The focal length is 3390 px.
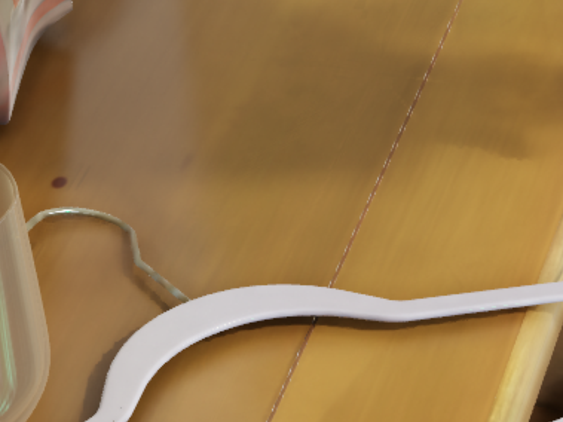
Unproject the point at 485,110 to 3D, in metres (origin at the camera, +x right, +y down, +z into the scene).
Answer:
(0.087, -0.043, 1.456)

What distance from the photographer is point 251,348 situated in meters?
1.30

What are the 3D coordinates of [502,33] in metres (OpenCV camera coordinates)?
(0.099, -0.079, 1.513)

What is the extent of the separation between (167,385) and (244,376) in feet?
0.10

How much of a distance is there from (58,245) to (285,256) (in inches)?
3.60

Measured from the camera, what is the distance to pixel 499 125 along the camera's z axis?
1.45 metres

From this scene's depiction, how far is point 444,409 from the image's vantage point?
127.1cm

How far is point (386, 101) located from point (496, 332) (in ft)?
0.58

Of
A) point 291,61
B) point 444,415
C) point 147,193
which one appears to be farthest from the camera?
point 291,61

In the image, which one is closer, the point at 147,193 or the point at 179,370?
the point at 179,370

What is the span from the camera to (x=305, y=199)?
1.39 m

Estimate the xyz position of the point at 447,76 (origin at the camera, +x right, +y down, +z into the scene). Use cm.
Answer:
(7.3, -5.9, 148.0)

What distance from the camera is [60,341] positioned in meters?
1.30

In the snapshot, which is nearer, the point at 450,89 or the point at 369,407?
the point at 369,407

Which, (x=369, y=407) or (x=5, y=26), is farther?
(x=5, y=26)

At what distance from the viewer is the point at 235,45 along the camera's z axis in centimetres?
150.1

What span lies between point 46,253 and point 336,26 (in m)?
0.22

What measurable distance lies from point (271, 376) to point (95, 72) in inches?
9.49

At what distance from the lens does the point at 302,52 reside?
1.50m

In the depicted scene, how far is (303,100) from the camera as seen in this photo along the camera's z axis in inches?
57.54

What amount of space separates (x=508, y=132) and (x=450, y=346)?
0.534 feet

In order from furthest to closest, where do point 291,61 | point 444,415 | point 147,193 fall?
point 291,61 → point 147,193 → point 444,415

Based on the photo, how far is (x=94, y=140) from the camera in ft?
4.70
